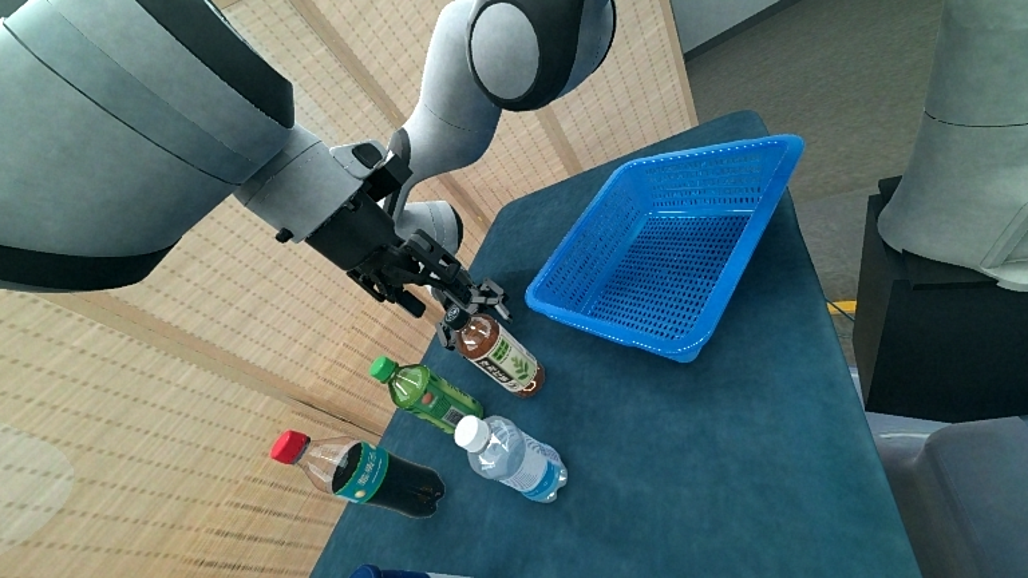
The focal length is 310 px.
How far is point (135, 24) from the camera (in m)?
0.132
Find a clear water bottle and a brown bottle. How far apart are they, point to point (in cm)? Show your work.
Clear water bottle: pixel (538, 475), depth ≈ 33.7 cm
Brown bottle: pixel (483, 344), depth ≈ 40.1 cm
Difference across the image ≈ 14.9 cm
Depth difference = 40.1 - 33.7 = 6.4 cm
Distance = √(difference across the image² + depth difference²) = √(14.9² + 6.4²) = 16.2 cm
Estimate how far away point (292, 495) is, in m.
0.960
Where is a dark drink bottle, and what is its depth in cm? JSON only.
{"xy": [352, 482], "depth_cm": 36.3}
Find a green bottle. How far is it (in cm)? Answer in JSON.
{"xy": [429, 402], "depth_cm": 43.6}
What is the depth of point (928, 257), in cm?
30.8
